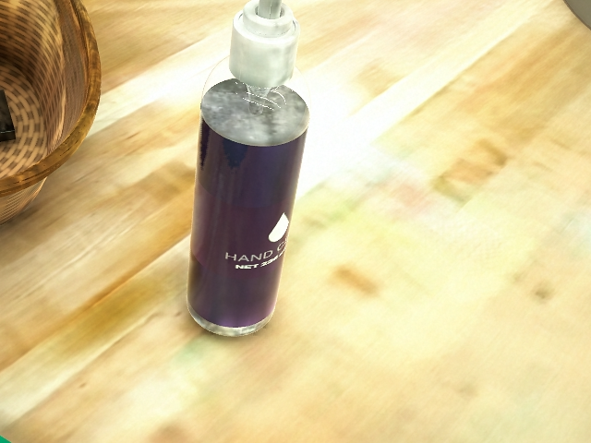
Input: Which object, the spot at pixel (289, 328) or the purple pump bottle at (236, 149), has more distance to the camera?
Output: the spot at pixel (289, 328)
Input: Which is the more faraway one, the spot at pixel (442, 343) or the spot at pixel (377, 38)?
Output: the spot at pixel (377, 38)
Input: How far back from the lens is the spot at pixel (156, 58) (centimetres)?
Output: 63.5cm
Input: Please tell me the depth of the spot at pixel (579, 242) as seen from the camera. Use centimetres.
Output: 55.7cm
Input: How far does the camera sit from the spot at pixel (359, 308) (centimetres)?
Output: 49.2cm
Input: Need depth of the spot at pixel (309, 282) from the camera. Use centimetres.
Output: 50.1cm
